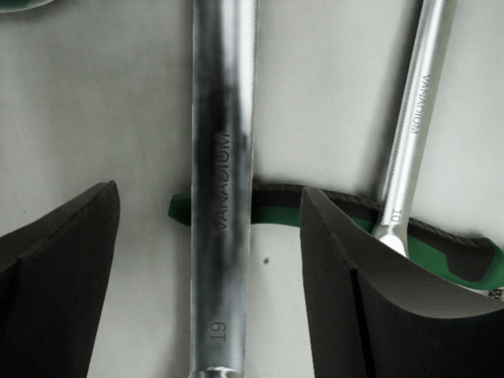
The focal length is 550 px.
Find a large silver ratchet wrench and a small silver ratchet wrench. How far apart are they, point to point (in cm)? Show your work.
Large silver ratchet wrench: pixel (212, 242), depth ≈ 17.5 cm
Small silver ratchet wrench: pixel (419, 91), depth ≈ 16.9 cm
Gap in the image plane ≈ 8.0 cm
Depth gap = 17.5 - 16.9 = 0.6 cm
Straight-line distance = √(gap in the image plane² + depth gap²) = √(8.0² + 0.6²) = 8.0 cm
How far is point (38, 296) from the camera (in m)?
0.092
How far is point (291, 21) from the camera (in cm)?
17.6
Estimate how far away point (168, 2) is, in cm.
17.3
